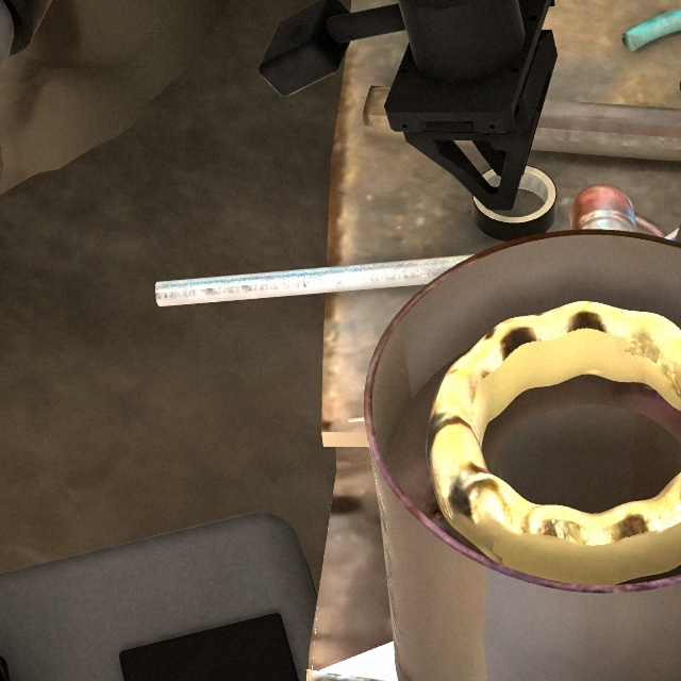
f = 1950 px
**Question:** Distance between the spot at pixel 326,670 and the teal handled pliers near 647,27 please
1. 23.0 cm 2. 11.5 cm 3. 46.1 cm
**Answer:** 3. 46.1 cm

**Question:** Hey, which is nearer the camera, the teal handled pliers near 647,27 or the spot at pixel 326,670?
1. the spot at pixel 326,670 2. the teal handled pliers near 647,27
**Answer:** 1. the spot at pixel 326,670

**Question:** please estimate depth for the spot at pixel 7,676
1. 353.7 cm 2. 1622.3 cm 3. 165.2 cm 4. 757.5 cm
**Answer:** 3. 165.2 cm

